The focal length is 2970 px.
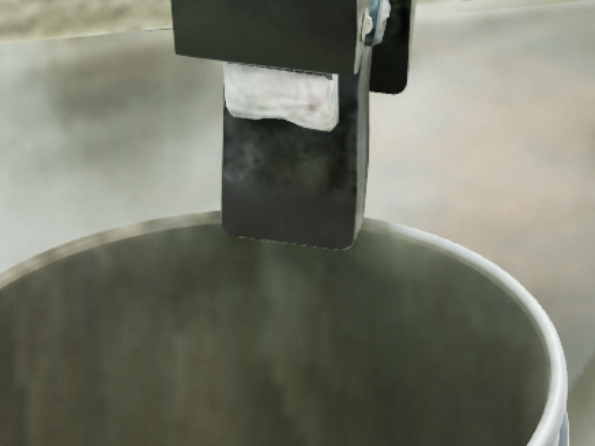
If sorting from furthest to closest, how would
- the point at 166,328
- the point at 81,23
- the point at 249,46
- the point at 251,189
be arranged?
the point at 81,23 → the point at 166,328 → the point at 251,189 → the point at 249,46

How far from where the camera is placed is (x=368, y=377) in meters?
0.501

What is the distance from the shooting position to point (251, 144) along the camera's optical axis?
1.512 ft

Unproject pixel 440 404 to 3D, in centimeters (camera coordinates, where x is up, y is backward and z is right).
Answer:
(-3.0, -49.4, 2.4)

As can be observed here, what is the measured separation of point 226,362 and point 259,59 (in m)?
0.094

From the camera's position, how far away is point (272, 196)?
465 millimetres

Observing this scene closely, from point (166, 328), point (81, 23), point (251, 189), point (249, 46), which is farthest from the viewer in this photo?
point (81, 23)

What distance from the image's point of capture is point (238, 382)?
1.662 feet

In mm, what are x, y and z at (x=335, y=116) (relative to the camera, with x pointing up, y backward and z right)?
(16, -451, 6)

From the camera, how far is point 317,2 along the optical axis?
0.413m

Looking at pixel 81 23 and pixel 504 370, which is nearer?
pixel 504 370

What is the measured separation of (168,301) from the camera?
1.629 ft

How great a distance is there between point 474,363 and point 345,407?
32mm

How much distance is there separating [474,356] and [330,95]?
62mm

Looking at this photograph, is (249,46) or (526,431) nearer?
(249,46)

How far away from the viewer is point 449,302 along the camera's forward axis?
48.2 centimetres

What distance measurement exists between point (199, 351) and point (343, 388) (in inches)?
1.00

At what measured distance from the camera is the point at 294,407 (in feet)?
1.668

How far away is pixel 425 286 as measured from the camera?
48.4 centimetres

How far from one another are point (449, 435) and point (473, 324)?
0.084 feet

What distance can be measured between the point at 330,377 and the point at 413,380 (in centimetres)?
1.6

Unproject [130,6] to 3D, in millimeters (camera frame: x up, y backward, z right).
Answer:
(46, -631, -36)

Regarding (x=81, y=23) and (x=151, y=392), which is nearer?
(x=151, y=392)
